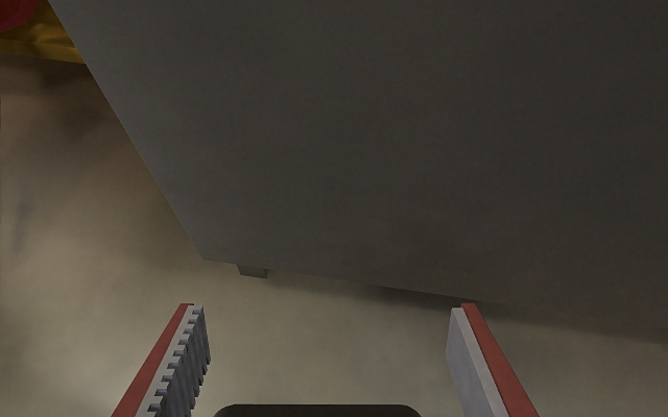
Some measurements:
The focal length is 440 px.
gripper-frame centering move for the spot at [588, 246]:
Right: 8.7 inches, then down: 4.0 inches.
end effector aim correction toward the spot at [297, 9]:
Left: 0.6 inches, then up: 3.3 inches.
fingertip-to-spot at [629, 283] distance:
16.7 inches.
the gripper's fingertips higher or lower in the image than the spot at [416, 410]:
Higher.
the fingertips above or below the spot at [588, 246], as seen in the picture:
Below.
